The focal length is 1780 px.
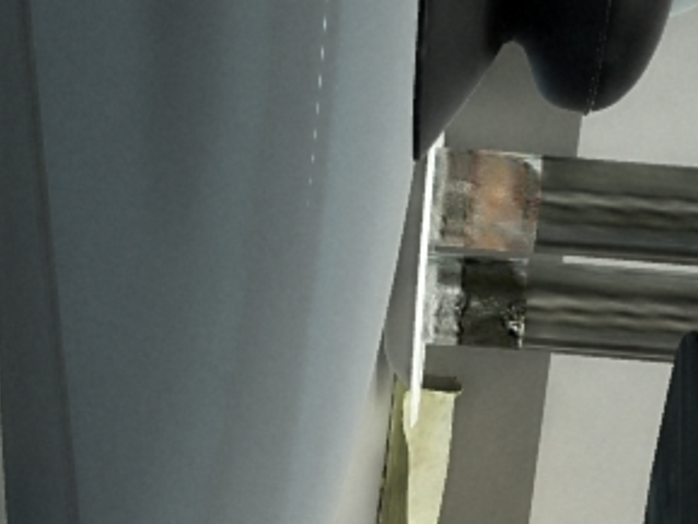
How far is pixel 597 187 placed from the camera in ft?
2.980

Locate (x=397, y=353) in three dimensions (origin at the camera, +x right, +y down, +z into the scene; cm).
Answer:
(2.5, 4.8, 93.0)

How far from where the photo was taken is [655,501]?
0.398 feet

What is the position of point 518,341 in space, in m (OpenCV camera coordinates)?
(0.092, 0.044, 0.978)

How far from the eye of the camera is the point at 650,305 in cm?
96.5

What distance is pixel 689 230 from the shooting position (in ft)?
2.969

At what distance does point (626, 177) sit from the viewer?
911 mm

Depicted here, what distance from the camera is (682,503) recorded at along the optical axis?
0.114m

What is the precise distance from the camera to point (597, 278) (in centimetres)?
97.3

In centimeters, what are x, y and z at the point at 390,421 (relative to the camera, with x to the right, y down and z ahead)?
(2.6, 10.3, 114.6)

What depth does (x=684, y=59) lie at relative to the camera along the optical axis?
1.058 meters

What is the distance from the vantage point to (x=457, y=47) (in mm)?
192
